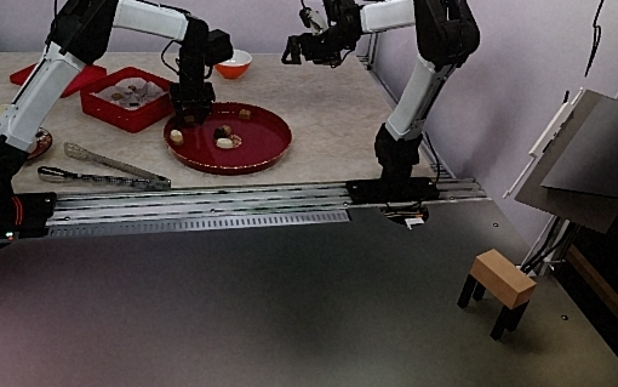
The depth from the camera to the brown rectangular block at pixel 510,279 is 0.88 m.
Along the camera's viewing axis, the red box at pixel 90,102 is 1.33 m out.
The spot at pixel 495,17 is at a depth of 1.20 m.
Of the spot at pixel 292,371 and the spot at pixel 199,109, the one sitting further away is the spot at pixel 199,109.
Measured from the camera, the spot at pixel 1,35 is 1.62 m away.
